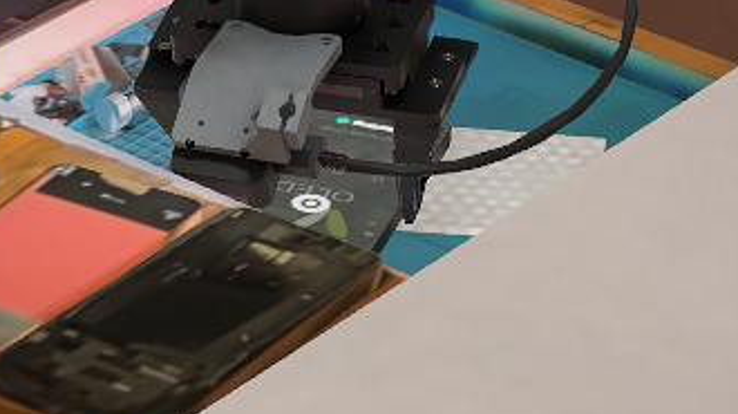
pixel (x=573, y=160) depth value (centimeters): 194
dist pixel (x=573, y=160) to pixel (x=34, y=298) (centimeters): 38
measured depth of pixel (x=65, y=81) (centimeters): 201
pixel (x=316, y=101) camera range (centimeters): 178
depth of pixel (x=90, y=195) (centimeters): 171
